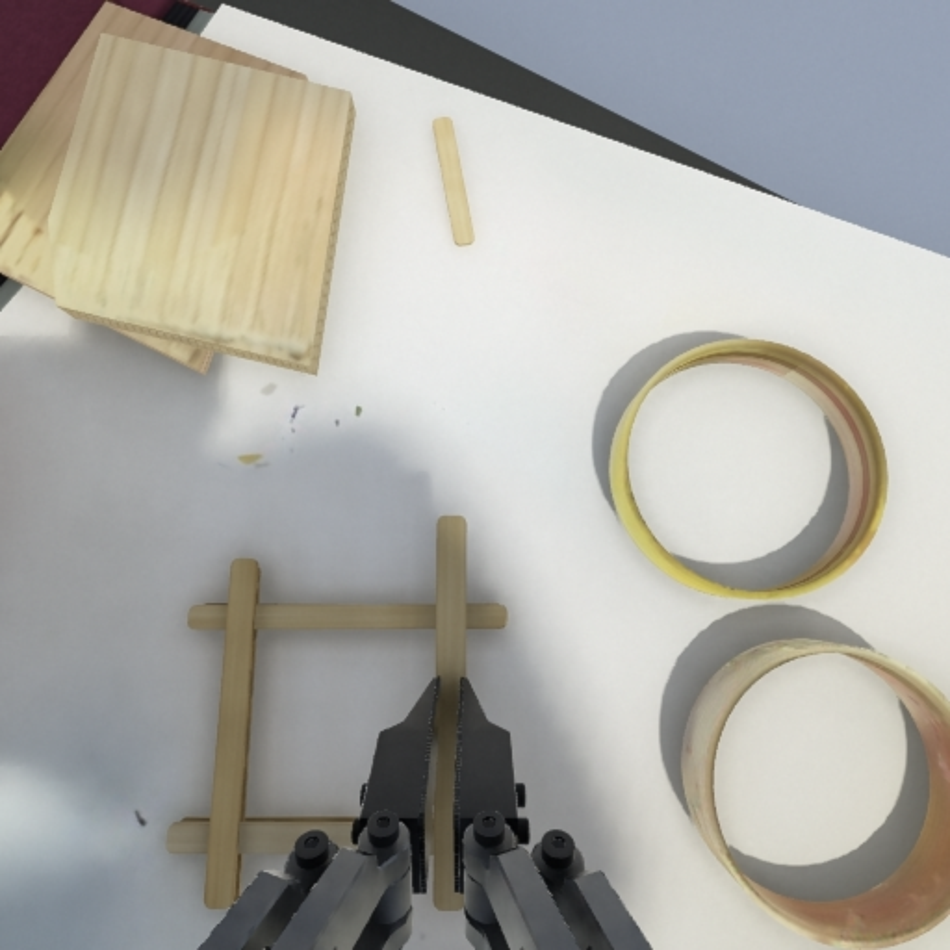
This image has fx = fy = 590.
> Would a 100 mm advance of the TCP along its approach vector fall short of the yellow tape roll at column 772, row 359?
no
> Specify the displacement of the fingertips to the popsicle stick at column 399, row 613, resolved along the gripper's left-right, up-down and forward-back axes. (Unit: millimeters)
20 mm left, 6 mm up, 32 mm forward
> Could you tell me the side and height adjustment to line the gripper up with the yellow tape roll at column 772, row 359? (Unit: millimeters)
121 mm right, 92 mm up
> gripper to the wooden panel at column 180, row 177: go left or go right?
left
> The wooden panel at column 180, row 177: how far above or below the gripper axis, as the wrist camera sees it? (Unit: millimeters)
160 mm up
